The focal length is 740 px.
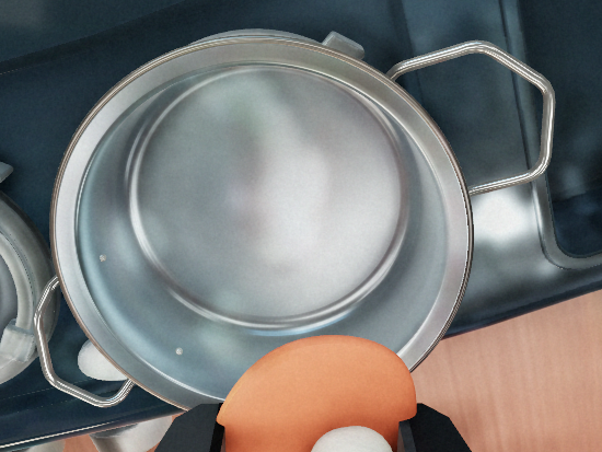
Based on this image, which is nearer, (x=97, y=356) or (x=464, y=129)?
(x=464, y=129)

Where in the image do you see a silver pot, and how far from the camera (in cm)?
(229, 146), 19.9 cm

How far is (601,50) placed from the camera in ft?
0.746

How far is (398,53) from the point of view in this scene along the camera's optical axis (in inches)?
7.87

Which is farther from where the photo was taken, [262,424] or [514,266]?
[514,266]

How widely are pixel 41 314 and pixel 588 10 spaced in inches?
7.03

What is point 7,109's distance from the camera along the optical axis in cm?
20.8

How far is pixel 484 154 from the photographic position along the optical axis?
20.7cm

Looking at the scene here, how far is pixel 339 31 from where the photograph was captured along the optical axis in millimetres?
198

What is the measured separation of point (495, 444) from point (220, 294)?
0.486ft

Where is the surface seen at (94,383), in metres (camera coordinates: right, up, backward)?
(-0.067, -0.051, -0.241)

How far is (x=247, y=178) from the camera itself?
7.96 inches

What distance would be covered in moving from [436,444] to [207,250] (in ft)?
0.320

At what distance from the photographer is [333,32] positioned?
0.196 metres

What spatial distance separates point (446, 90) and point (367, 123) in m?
0.024

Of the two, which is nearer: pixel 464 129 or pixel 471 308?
pixel 464 129

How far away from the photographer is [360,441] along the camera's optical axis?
131mm

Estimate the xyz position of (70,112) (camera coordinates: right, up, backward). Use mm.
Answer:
(-65, 32, -208)
